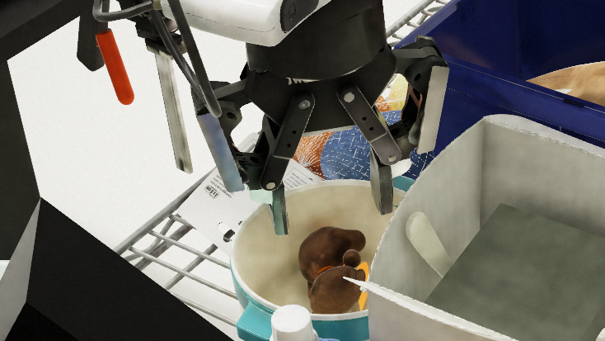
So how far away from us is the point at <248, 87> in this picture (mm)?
827mm.
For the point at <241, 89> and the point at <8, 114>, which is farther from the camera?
The point at <8, 114>.
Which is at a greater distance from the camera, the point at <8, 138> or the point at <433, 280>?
The point at <8, 138>.
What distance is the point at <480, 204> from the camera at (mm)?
878mm.
